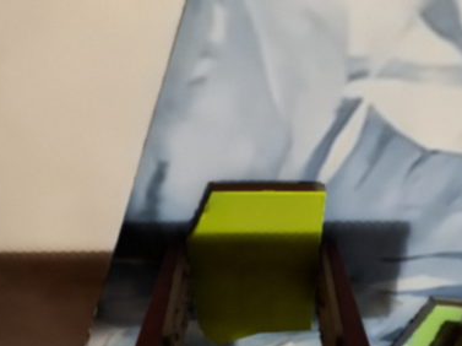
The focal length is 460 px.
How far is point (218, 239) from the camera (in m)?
0.145
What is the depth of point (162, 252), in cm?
15.6
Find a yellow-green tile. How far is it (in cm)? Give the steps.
Position in the image: (235, 231)
Opposite edges: (189, 264), (317, 264)
Size in pixels = 317 - 189 = 128 px
Real size ≈ 4.2 cm
Depth = focal length × real size / size in pixels = 460 × 4.2 / 128 = 15.1 cm
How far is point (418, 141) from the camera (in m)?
0.132
